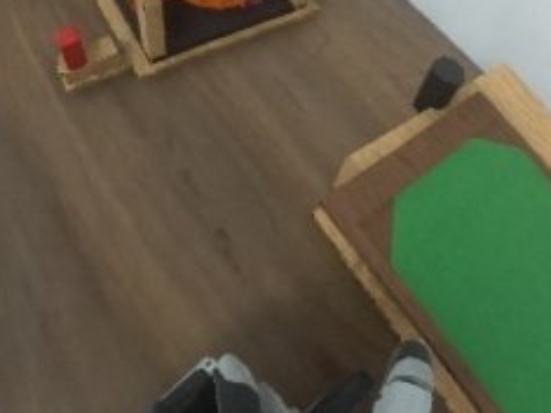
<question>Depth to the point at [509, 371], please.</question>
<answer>Maybe 8.3 inches.</answer>
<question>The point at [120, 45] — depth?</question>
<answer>13.0 inches from the camera.</answer>
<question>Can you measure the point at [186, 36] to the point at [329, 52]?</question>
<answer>Around 4.6 inches.</answer>
